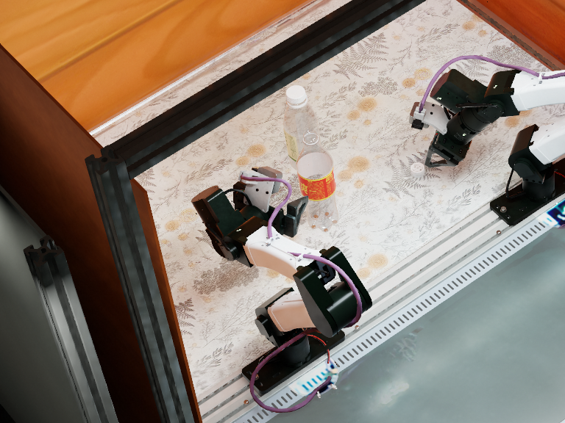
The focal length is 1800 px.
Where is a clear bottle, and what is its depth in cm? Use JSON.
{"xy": [318, 173], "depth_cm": 342.4}
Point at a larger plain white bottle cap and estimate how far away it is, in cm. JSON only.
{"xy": [296, 93], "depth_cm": 353.5}
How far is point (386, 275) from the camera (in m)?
3.469
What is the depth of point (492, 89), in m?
3.369
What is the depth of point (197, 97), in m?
2.427
